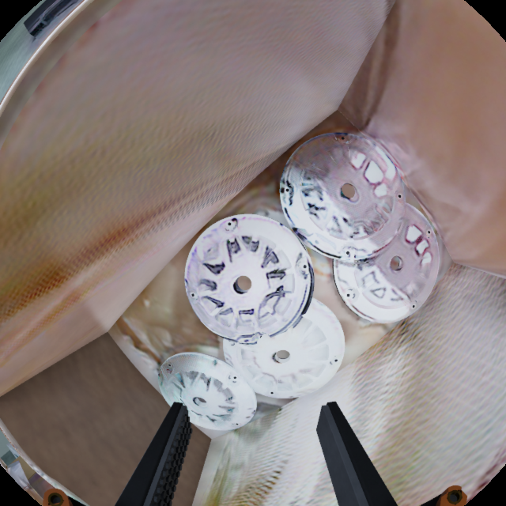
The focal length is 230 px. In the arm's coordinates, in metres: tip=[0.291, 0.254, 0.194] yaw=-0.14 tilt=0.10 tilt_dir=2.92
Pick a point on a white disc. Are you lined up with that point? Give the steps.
White disc: at (293, 281)
Spot straight below the gripper: (266, 321)
Error right in the image ≈ 0.026 m
Error up in the image ≈ 0.044 m
Image right, in the arm's axes = (cos(yaw), sin(yaw)) = (cos(-0.14), sin(-0.14)) = (0.990, -0.140)
Image up, in the arm's axes = (-sin(yaw), cos(yaw)) = (0.140, 0.990)
Move = error right × image right + error up × image up = 0.026 × (0.990, -0.140) + 0.044 × (0.140, 0.990) = (0.032, 0.040) m
Target = tip + move = (0.291, 0.254) + (0.032, 0.040) = (0.323, 0.294) m
Distance to move = √(0.032² + 0.040²) = 0.051 m
Lined up (within 0.02 m)? 0.051 ≥ 0.02, so no
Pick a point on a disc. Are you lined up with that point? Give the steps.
Disc: at (403, 284)
Spot straight below the gripper: (266, 321)
Error right in the image ≈ 0.149 m
Error up in the image ≈ 0.039 m
Image right, in the arm's axes = (cos(yaw), sin(yaw)) = (cos(-0.14), sin(-0.14)) = (0.990, -0.140)
Image up, in the arm's axes = (-sin(yaw), cos(yaw)) = (0.140, 0.990)
Move = error right × image right + error up × image up = 0.149 × (0.990, -0.140) + 0.039 × (0.140, 0.990) = (0.153, 0.018) m
Target = tip + move = (0.291, 0.254) + (0.153, 0.018) = (0.444, 0.272) m
Distance to move = √(0.153² + 0.018²) = 0.154 m
Lined up (within 0.02 m)? 0.154 ≥ 0.02, so no
